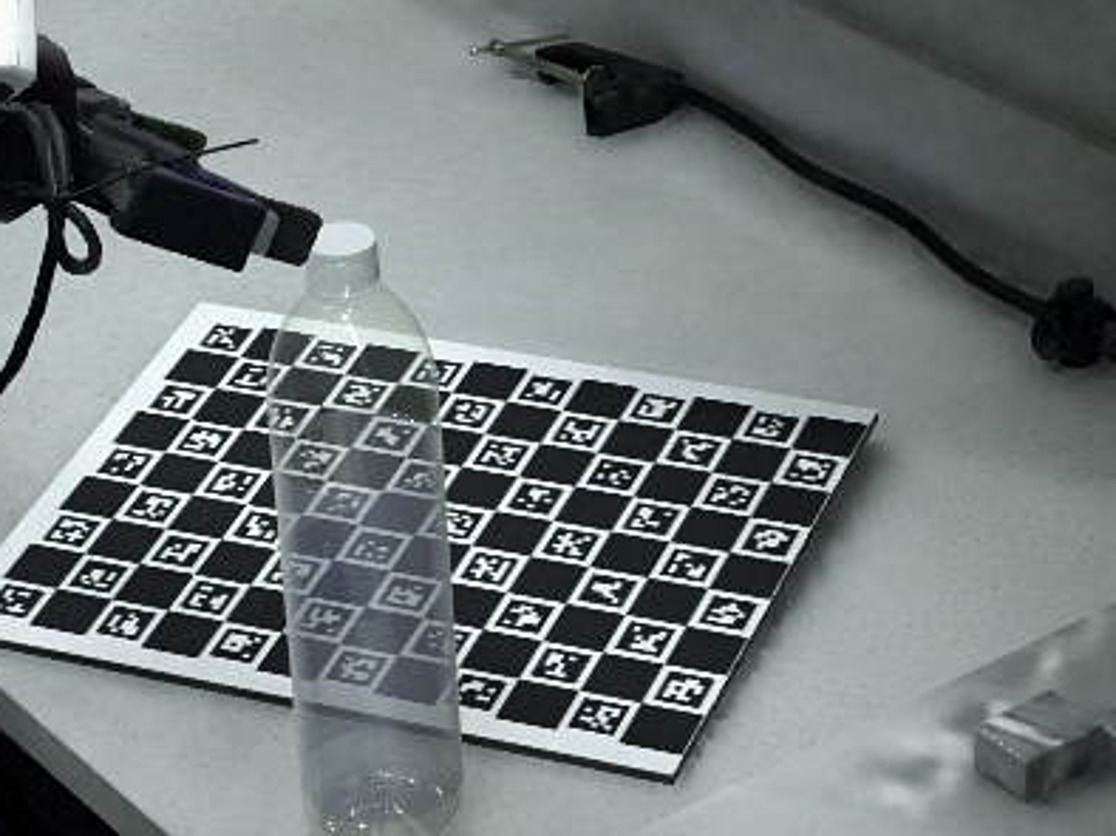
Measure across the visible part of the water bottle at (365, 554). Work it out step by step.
Real size ≈ 7.2 cm
Edges: (280, 561), (449, 549)
Apparent size = √((449 − 280)² + (561 − 549)²) = 169 px
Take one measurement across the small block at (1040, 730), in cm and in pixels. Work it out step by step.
Real size ≈ 4.1 cm
Edges: (1029, 700), (1062, 785)
Apparent size = √((1062 − 1029)² + (785 − 700)²) = 91 px
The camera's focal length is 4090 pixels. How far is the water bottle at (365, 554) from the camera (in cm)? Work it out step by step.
Distance = focal length × real size / apparent size = 4090 × 7.2 / 169 = 174.2 cm
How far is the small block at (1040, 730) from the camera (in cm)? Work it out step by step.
Distance = focal length × real size / apparent size = 4090 × 4.1 / 91 = 184.3 cm
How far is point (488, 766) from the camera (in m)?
1.84
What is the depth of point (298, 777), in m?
1.84
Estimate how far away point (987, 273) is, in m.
2.15
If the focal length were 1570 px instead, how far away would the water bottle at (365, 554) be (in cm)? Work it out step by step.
Distance = focal length × real size / apparent size = 1570 × 7.2 / 169 = 66.9 cm
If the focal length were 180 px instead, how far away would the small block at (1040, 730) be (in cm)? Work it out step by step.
Distance = focal length × real size / apparent size = 180 × 4.1 / 91 = 8.1 cm
